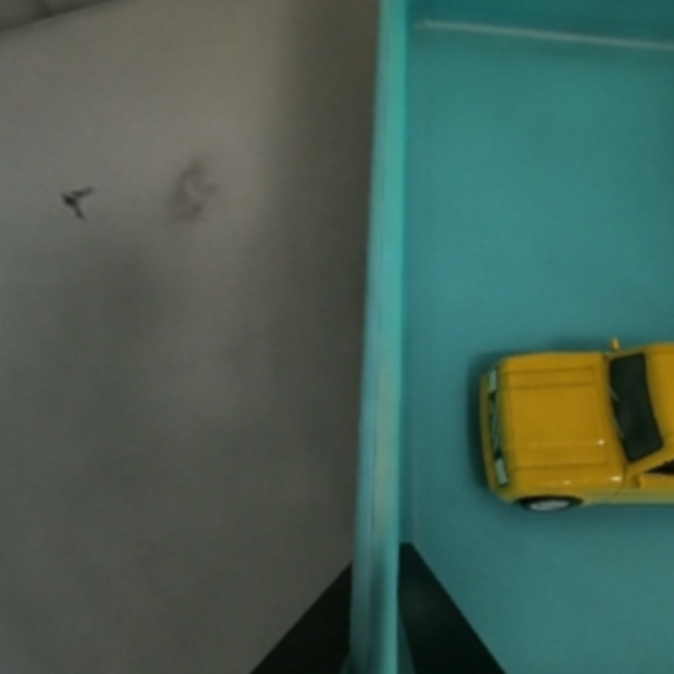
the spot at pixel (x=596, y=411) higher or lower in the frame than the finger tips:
higher
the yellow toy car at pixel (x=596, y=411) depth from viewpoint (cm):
16.5
